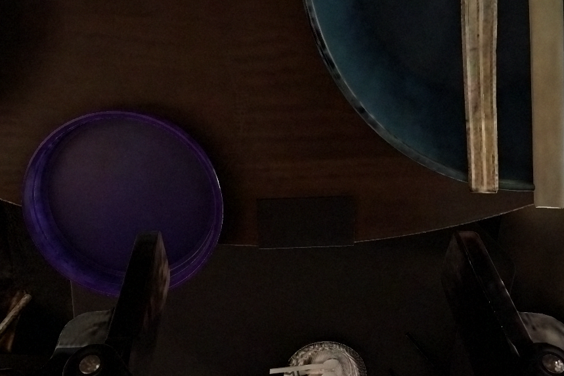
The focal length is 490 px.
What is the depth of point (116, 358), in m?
0.105
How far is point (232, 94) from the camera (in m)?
0.230
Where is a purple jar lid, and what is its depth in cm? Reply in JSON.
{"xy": [138, 160], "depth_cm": 23.6}
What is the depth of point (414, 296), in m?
1.020
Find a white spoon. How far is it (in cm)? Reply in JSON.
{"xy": [327, 363], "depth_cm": 105.3}
